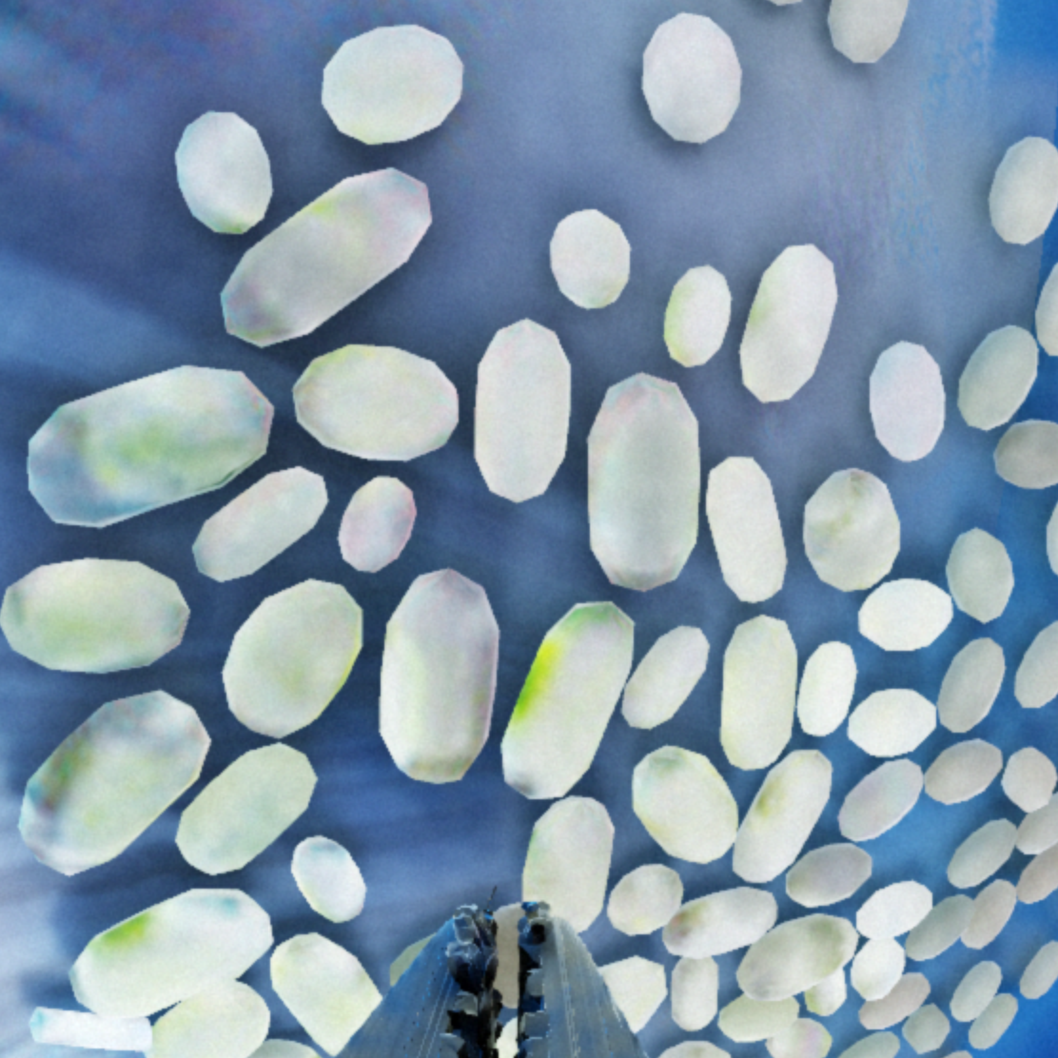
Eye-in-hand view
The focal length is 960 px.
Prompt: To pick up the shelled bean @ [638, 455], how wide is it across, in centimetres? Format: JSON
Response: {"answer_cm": 1.0}

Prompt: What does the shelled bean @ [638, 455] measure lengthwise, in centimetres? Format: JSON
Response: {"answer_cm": 2.1}

